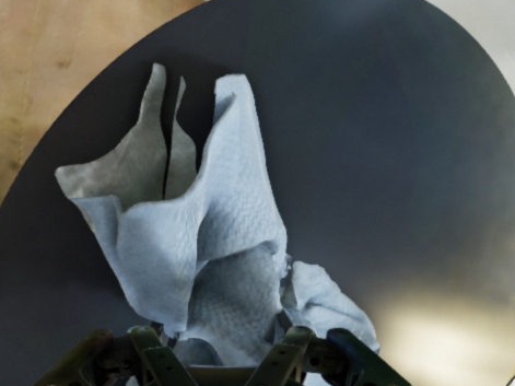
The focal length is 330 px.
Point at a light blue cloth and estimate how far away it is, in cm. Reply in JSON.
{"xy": [206, 249], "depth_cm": 16.6}
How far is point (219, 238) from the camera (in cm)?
16.7
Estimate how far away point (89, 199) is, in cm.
13.7
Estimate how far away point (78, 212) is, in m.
0.189
